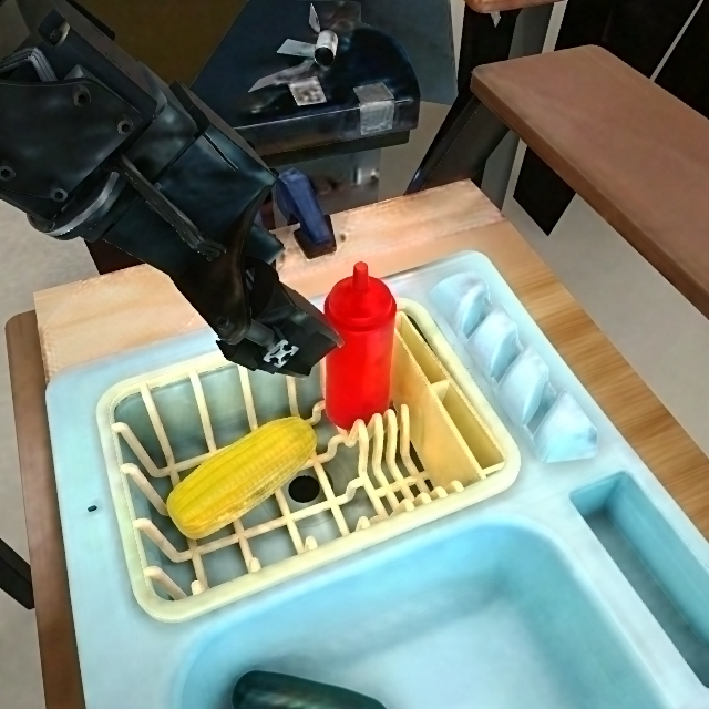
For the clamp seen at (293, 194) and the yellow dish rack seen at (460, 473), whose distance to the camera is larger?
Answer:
the clamp
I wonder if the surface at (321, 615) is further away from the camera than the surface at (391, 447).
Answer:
no
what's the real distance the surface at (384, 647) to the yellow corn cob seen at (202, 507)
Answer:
111 mm
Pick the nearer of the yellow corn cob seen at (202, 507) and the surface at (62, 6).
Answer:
the surface at (62, 6)
